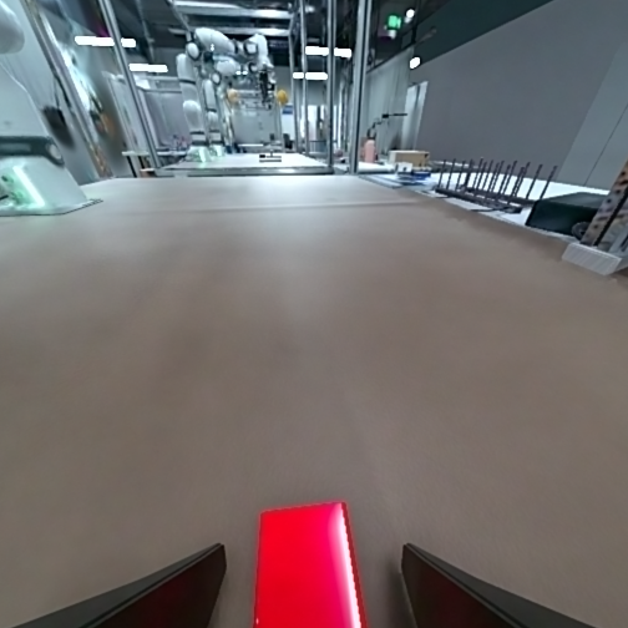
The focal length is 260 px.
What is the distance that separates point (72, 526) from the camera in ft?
0.35

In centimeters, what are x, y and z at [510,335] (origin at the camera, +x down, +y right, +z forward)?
(2.1, 17.0, 21.5)

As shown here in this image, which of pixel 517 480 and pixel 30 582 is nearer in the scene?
pixel 30 582

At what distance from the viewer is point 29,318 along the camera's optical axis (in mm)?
250

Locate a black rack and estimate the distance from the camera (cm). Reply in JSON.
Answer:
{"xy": [486, 202], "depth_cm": 71.3}

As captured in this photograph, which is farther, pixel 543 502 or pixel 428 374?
pixel 428 374

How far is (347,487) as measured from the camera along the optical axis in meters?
0.12

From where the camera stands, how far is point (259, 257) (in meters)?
0.38

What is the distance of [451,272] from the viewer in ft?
1.08

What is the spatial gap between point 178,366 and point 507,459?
0.704 ft

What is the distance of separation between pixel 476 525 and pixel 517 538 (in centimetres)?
1.6

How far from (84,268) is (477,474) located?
466mm

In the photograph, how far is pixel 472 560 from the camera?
91 millimetres

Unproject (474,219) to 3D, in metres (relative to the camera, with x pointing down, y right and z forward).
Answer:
(-0.193, 0.341, 0.554)

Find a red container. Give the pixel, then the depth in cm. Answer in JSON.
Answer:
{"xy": [300, 577], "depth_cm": 6.8}

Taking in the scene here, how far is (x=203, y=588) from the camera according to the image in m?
0.07

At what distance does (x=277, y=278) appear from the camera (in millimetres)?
320

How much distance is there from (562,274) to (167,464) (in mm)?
453

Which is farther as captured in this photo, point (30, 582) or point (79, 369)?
point (79, 369)
